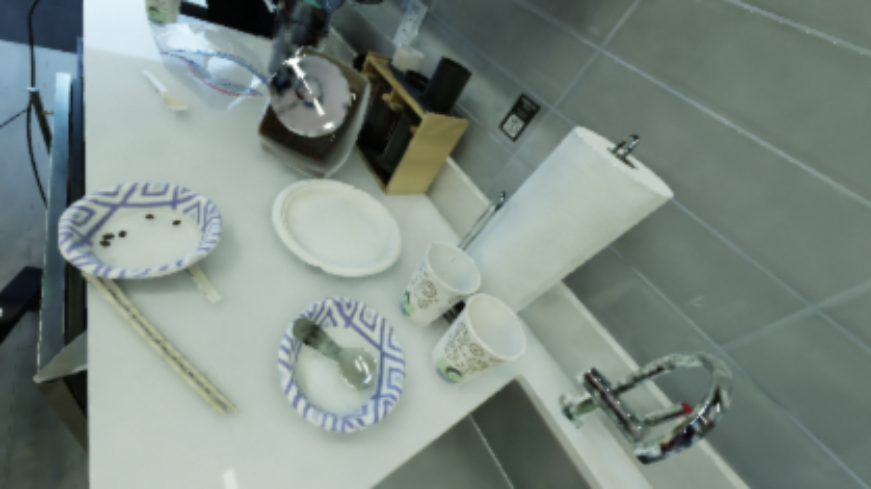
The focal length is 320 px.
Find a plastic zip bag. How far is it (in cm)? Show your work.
Pixel: (194, 48)
Edges: (185, 86), (231, 33)
Apparent size = √((231 - 185)² + (86 - 33)²) = 70 px
Real size ≈ 14.3 cm
Distance from the camera = focal length × real size / apparent size = 320 × 14.3 / 70 = 65.4 cm
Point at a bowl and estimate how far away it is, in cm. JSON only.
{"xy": [352, 323], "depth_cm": 42.3}
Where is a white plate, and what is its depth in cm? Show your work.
Pixel: (337, 238)
Edges: (274, 199), (398, 255)
Apparent size = √((398 - 274)² + (255 - 199)²) = 136 px
Real size ≈ 22.3 cm
Distance from the camera = focal length × real size / apparent size = 320 × 22.3 / 136 = 52.5 cm
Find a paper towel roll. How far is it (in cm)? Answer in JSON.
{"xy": [599, 192], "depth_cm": 35.1}
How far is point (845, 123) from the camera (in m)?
0.330
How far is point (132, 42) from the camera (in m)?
0.677
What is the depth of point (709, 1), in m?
0.397
